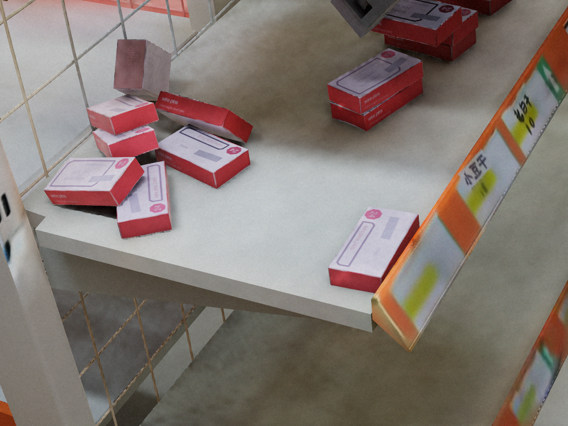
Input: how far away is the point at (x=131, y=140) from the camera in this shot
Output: 85.5 cm
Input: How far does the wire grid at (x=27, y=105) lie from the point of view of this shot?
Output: 86.0 cm
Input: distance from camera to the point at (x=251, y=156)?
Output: 87.9 cm
